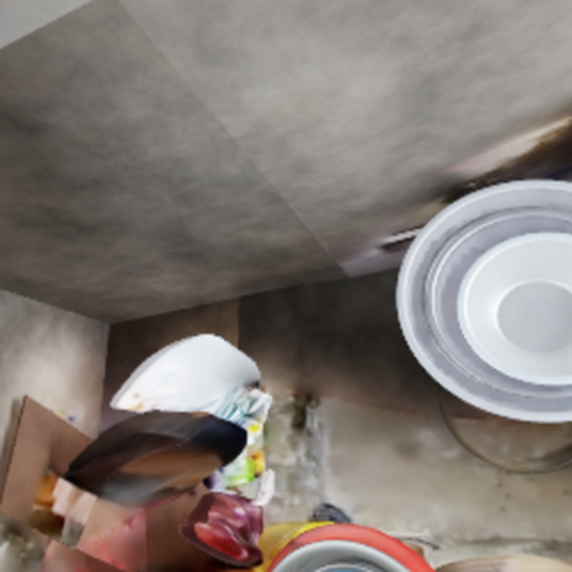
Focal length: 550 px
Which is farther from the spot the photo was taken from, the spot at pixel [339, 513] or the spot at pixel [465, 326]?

spot at pixel [339, 513]

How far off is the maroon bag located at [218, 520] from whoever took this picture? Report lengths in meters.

2.09

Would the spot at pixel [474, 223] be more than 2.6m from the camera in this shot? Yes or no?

No.

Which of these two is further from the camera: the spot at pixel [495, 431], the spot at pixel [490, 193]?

spot at pixel [495, 431]

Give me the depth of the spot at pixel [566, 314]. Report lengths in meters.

1.60

